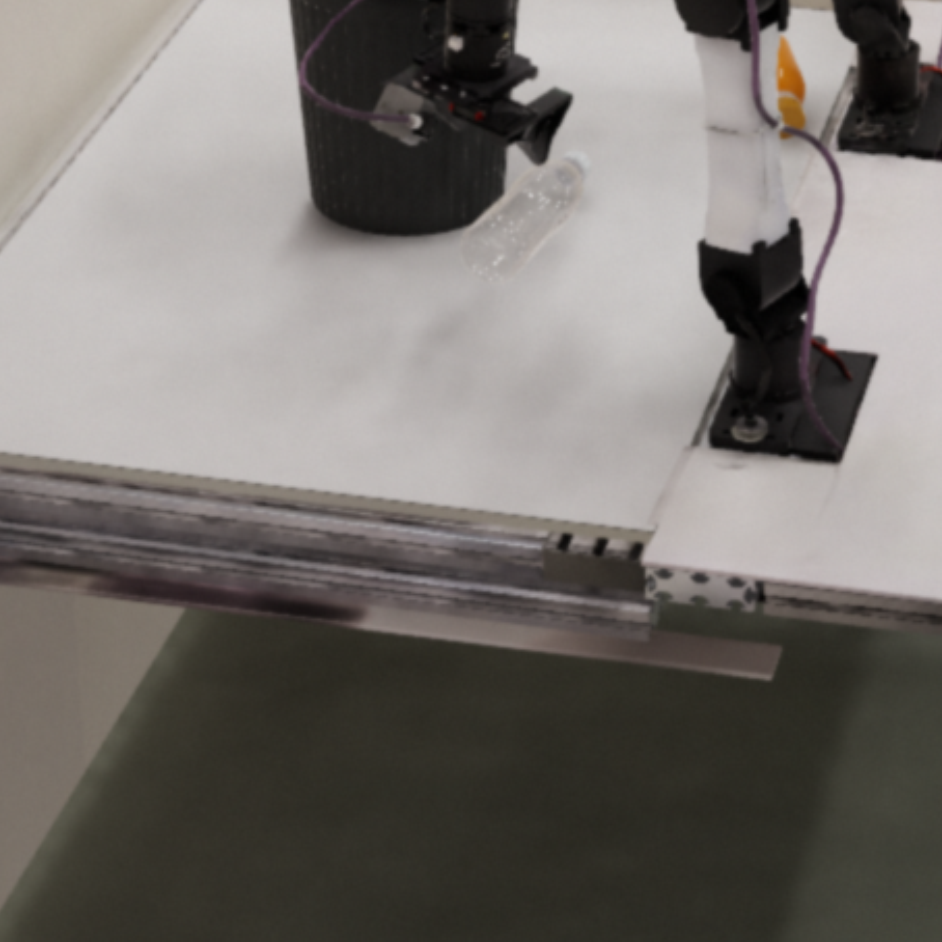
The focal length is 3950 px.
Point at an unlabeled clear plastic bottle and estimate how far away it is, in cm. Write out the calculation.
Pixel: (538, 196)
Opposite edges: (503, 195), (547, 239)
Span in pixels = √((547 − 503)² + (239 − 195)²) = 62 px
True span ≈ 5.8 cm
Distance from the camera = focal length × true span ÷ span in pixels = 3950 × 5.8 ÷ 62 = 369.5 cm
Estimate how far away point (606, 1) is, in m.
4.204
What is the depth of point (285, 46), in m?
4.100
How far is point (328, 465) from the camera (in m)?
3.323
